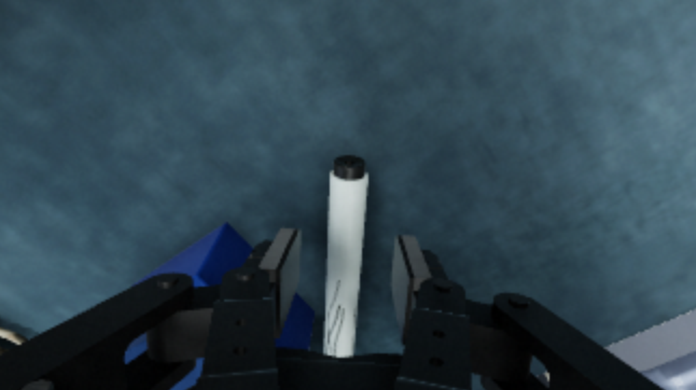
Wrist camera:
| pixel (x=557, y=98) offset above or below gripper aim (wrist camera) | up: 0.056 metres |
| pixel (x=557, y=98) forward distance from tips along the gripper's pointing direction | 0.027 metres |
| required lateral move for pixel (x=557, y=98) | right |
